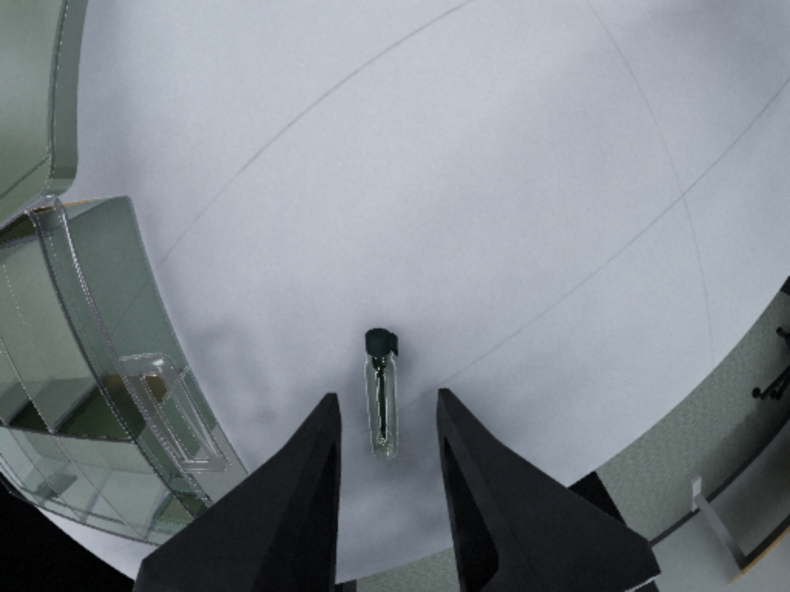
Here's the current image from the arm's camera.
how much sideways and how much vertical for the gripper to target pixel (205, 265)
Just 55 mm to the left and 43 mm up.
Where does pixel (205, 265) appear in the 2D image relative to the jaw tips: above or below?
In the 2D image, pixel (205, 265) is above the jaw tips.
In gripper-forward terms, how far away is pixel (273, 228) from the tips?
Approx. 15 mm.
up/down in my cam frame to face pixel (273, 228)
Up, in the image.
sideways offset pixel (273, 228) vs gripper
That's 31 mm to the left.
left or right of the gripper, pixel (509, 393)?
Right, judging by the image.
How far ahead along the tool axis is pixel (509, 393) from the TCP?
It's 9 mm.
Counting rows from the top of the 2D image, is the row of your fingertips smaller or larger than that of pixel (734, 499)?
The row number is smaller for the fingertips.
